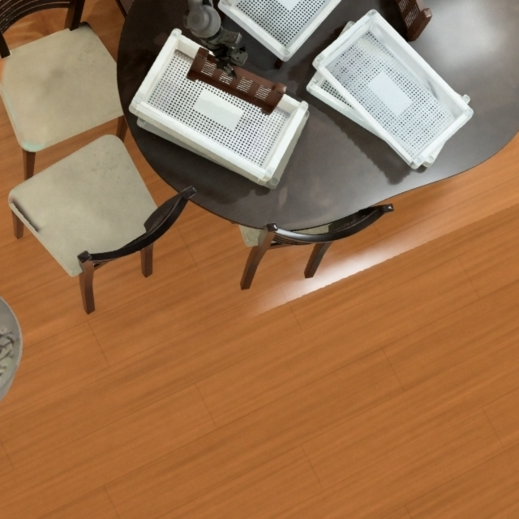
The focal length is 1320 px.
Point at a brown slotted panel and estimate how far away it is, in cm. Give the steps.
Location: (193, 70)
Edge pixels: (192, 62), (279, 102)
Apparent size = sqrt((279 - 192)^2 + (102 - 62)^2) = 96 px
Real size: about 30.6 cm
Depth = focal length * real size / apparent size = 1320 * 30.6 / 96 = 420.8 cm
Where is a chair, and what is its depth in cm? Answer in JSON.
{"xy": [79, 198], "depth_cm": 460.0}
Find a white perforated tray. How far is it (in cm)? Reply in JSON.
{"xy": [238, 15], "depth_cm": 448.2}
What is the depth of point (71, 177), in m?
4.617
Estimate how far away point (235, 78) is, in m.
4.162
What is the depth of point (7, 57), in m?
4.672
